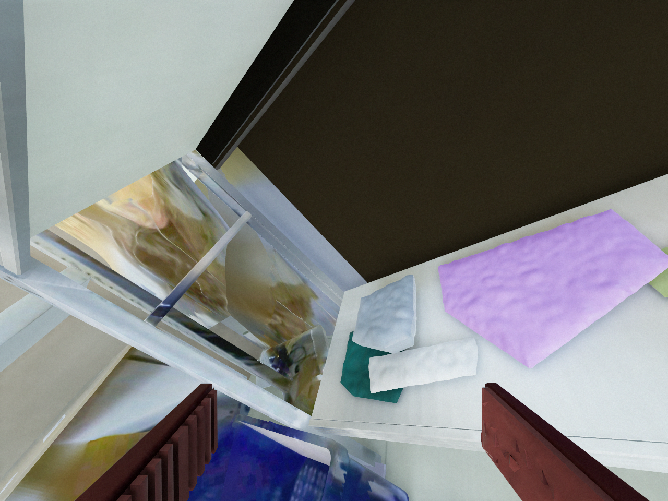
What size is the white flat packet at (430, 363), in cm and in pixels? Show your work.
Real size ≈ 19.9 cm
Edges: (369, 375), (477, 355)
Size in the image = √((477 − 369)² + (375 − 355)²) = 110 px
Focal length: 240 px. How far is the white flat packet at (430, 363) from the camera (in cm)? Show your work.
Depth = focal length × real size / size in the image = 240 × 19.9 / 110 = 43.4 cm
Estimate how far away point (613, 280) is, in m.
0.326
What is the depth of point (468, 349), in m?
0.399
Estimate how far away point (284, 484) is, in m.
0.726
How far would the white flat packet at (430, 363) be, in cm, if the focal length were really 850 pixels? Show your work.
Depth = focal length × real size / size in the image = 850 × 19.9 / 110 = 153.8 cm
